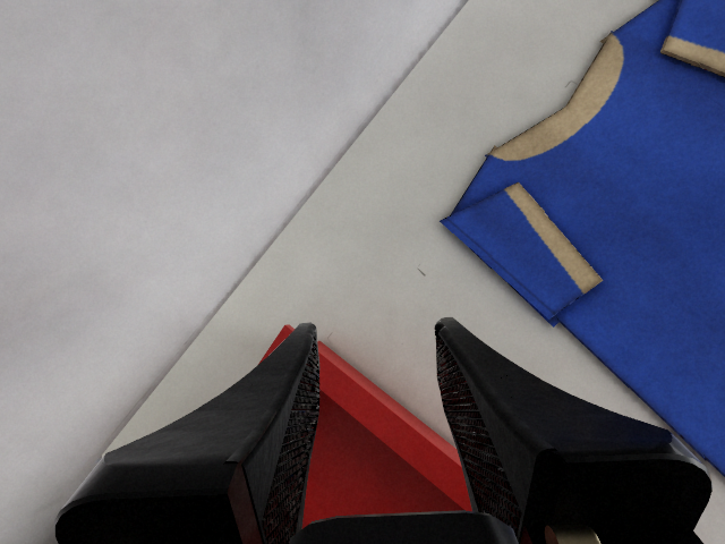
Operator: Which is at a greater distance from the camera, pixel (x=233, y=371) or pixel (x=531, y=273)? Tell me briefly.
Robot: The more distant is pixel (x=233, y=371).
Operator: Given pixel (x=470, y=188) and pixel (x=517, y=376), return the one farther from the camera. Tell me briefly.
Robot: Pixel (x=470, y=188) is the farther one.
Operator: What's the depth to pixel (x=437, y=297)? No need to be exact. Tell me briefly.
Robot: Maybe 31 cm.
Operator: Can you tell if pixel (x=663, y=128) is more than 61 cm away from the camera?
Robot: nope
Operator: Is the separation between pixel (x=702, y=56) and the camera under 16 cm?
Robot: nope
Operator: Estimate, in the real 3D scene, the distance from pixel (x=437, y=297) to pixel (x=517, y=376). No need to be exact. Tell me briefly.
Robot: Roughly 24 cm.
